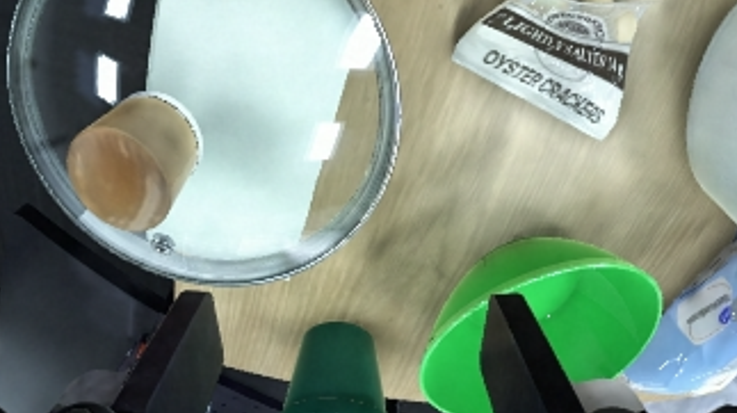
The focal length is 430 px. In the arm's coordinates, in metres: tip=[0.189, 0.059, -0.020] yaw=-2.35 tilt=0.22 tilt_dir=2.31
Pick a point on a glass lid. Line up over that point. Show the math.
Glass lid: at (254, 49)
Where the gripper would land: (356, 169)
Gap right in the image ~ -0.032 m
Gap up in the image ~ 0.046 m
Image right, in the arm's axes = (cos(yaw), sin(yaw)) = (cos(-2.35), sin(-2.35)) = (-0.703, -0.711)
Image up, in the arm's axes = (-sin(yaw), cos(yaw)) = (0.711, -0.703)
Move = gap right * image right + gap up * image up = -0.032 * (-0.703, -0.711) + 0.046 * (0.711, -0.703) = (0.055, -0.010) m
Goal = tip + move = (0.189, 0.059) + (0.055, -0.010) = (0.244, 0.049) m
Distance to move = sqrt(0.055**2 + (-0.010)**2) = 0.056 m
Lined up before the move (within 0.02 m)? 0.056 >= 0.02, so no
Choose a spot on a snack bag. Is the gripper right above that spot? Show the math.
Snack bag: at (537, 42)
Where the gripper would land: (356, 169)
Gap right in the image ~ 0.082 m
Gap up in the image ~ 0.037 m
Image right, in the arm's axes = (cos(yaw), sin(yaw)) = (cos(-2.35), sin(-2.35)) = (-0.703, -0.711)
Image up, in the arm's axes = (-sin(yaw), cos(yaw)) = (0.711, -0.703)
Move = gap right * image right + gap up * image up = 0.082 * (-0.703, -0.711) + 0.037 * (0.711, -0.703) = (-0.031, -0.084) m
Goal = tip + move = (0.189, 0.059) + (-0.031, -0.084) = (0.158, -0.025) m
Distance to move = sqrt((-0.031)**2 + (-0.084)**2) = 0.090 m
Lined up (within 0.02 m)? 0.090 >= 0.02, so no
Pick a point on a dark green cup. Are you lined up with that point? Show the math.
Dark green cup: at (343, 409)
Where the gripper would land: (356, 169)
Gap right in the image ~ -0.009 m
Gap up in the image ~ -0.160 m
Image right, in the arm's axes = (cos(yaw), sin(yaw)) = (cos(-2.35), sin(-2.35)) = (-0.703, -0.711)
Image up, in the arm's axes = (-sin(yaw), cos(yaw)) = (0.711, -0.703)
Move = gap right * image right + gap up * image up = -0.009 * (-0.703, -0.711) + (-0.160) * (0.711, -0.703) = (-0.107, 0.119) m
Goal = tip + move = (0.189, 0.059) + (-0.107, 0.119) = (0.082, 0.178) m
Distance to move = sqrt((-0.107)**2 + 0.119**2) = 0.160 m
Lined up (within 0.02 m)? 0.160 >= 0.02, so no
